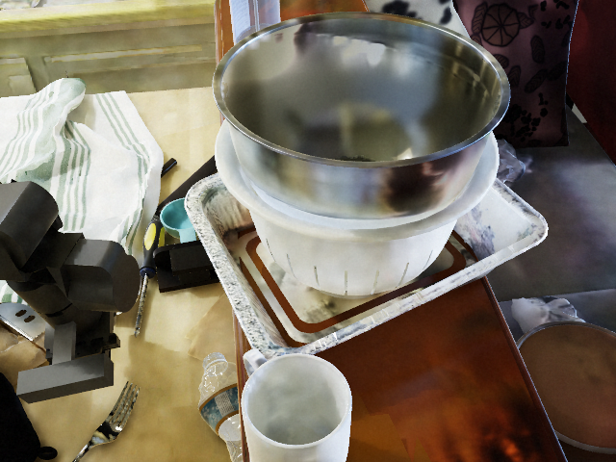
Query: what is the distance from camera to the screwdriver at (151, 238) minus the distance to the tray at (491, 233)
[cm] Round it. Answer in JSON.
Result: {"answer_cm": 23}
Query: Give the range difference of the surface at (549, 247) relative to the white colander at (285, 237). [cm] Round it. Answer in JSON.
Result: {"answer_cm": 102}
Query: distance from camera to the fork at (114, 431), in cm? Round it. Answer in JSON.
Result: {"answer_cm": 77}
